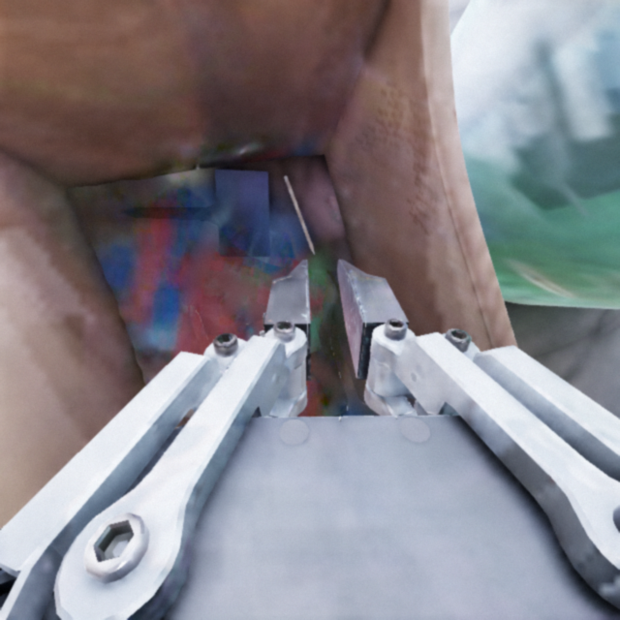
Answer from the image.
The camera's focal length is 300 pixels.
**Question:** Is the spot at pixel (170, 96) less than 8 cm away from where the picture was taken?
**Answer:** no

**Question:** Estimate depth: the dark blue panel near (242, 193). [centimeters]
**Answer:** About 22 cm.

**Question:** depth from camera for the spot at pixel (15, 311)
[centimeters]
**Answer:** Maybe 14 cm.

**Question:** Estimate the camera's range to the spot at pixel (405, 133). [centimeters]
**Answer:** The camera is 12 cm from the spot at pixel (405, 133).

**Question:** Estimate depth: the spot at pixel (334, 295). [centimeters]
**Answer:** I'd estimate 25 cm.

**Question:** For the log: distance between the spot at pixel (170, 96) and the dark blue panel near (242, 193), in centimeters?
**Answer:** Approximately 7 cm.

